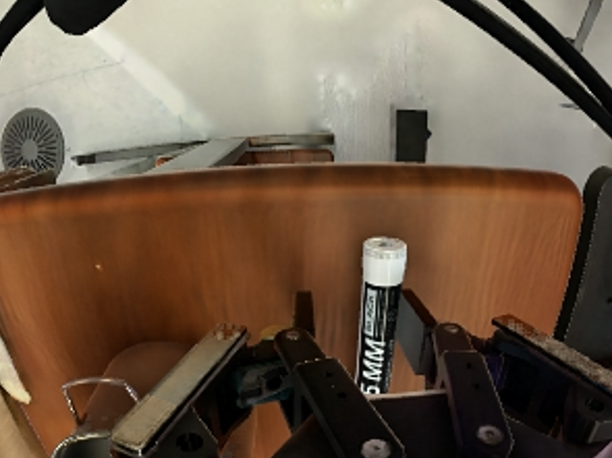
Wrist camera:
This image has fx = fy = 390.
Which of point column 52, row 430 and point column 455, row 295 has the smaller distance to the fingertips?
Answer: It's point column 455, row 295 that's closer.
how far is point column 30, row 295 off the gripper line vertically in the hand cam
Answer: Approximately 0.2 cm up.
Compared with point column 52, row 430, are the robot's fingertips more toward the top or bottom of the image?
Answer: The robot's fingertips are closer to the top edge than point column 52, row 430.
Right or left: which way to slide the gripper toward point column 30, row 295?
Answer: For point column 30, row 295, it's left.
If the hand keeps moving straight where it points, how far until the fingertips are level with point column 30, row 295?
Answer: Point column 30, row 295 is 0.8 cm ahead.
